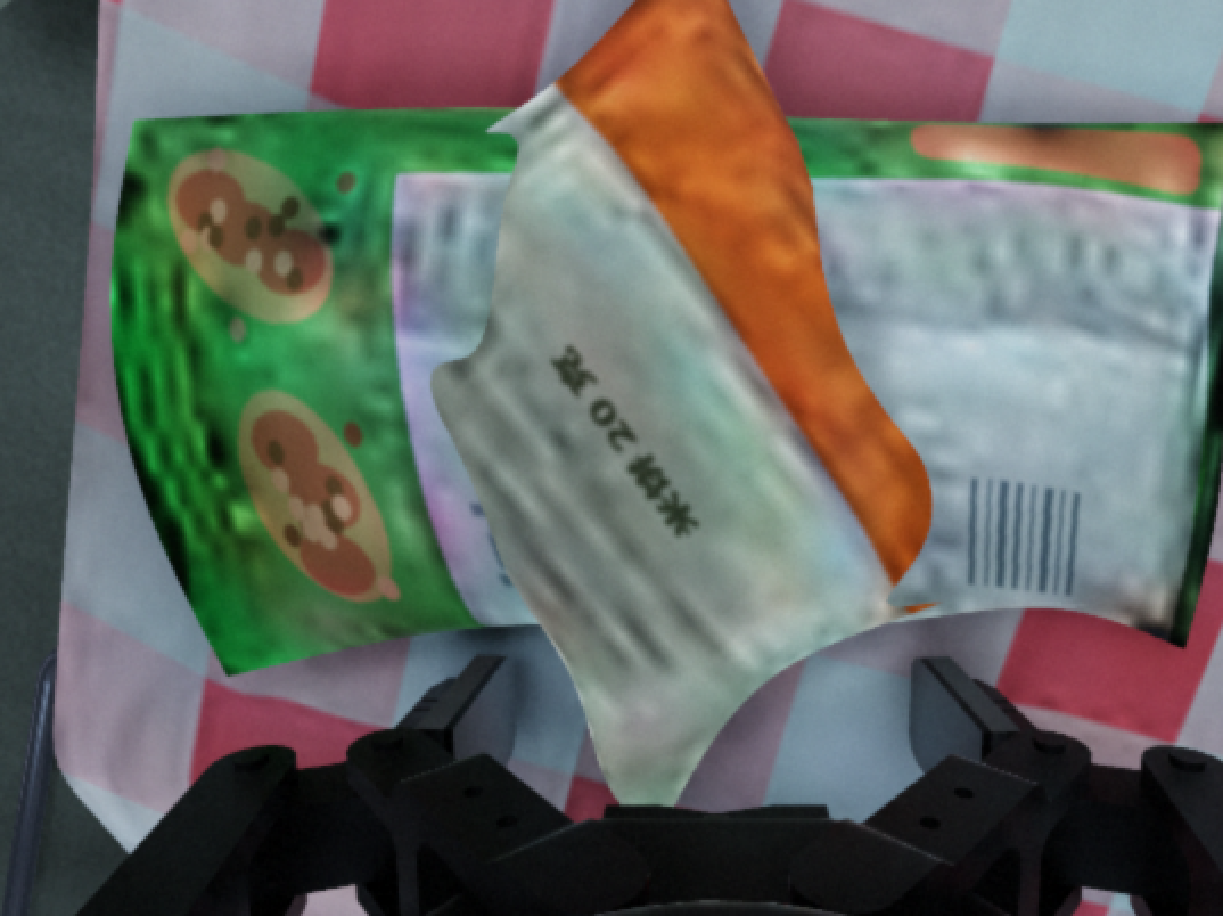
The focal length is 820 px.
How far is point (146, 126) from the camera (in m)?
0.140
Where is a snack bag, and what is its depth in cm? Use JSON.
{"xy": [253, 340], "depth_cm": 13.9}
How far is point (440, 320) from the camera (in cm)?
13.4
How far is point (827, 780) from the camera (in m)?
0.179
